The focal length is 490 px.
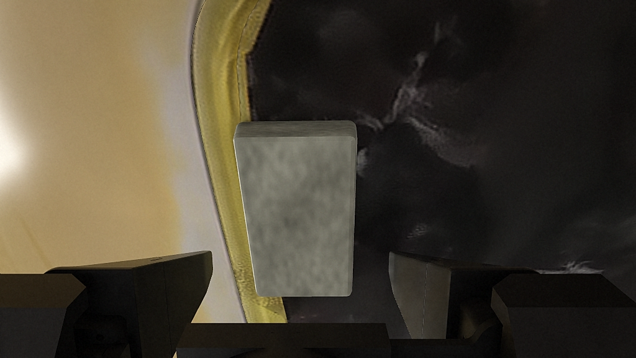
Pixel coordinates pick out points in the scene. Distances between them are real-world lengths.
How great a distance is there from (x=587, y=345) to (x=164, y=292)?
126mm

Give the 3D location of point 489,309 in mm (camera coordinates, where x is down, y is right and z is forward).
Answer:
(37, 49, 139)

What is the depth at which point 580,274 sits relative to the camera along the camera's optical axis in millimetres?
138

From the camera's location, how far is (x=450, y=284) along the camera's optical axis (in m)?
0.144

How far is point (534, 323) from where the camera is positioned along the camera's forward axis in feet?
0.391

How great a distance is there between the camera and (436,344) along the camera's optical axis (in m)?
0.129

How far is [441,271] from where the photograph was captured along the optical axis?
0.151 metres

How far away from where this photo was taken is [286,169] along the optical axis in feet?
0.694

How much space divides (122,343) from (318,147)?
0.340 feet

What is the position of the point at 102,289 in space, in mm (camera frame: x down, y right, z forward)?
(33, -64, 145)

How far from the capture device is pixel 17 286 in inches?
5.18

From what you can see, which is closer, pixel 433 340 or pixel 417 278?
pixel 433 340

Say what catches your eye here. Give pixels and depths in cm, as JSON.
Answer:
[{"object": "grey sanding block", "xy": [290, 164], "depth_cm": 21.0}]

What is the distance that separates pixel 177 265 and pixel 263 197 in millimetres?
57

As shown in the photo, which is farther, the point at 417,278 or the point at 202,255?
the point at 202,255

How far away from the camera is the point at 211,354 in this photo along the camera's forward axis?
110mm
